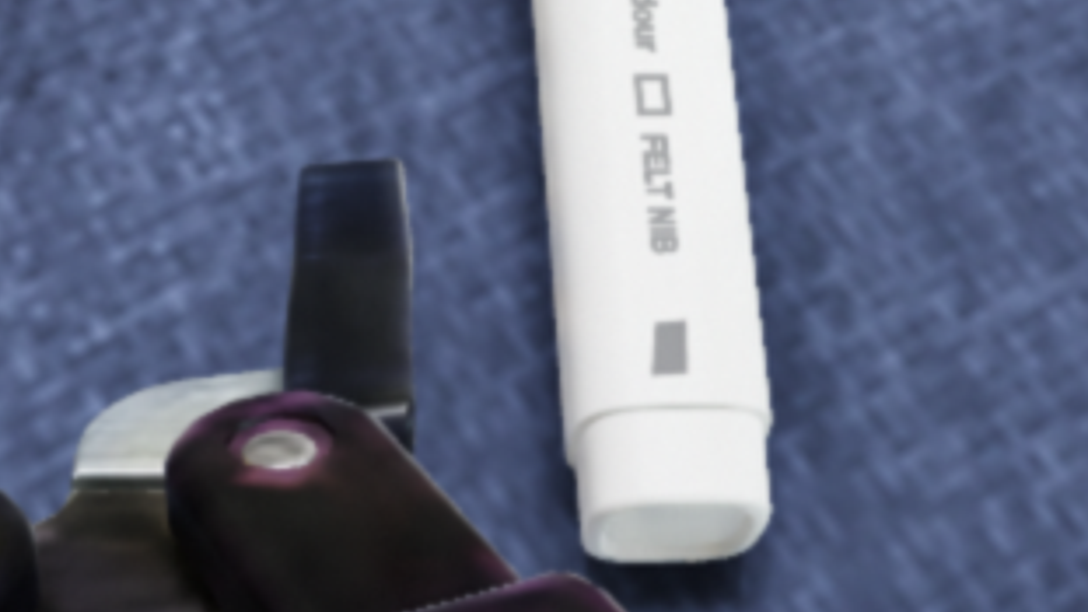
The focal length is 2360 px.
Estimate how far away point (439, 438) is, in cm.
20.6
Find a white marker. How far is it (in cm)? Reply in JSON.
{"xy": [655, 445], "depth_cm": 19.0}
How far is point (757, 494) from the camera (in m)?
0.19
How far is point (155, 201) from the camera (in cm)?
21.7
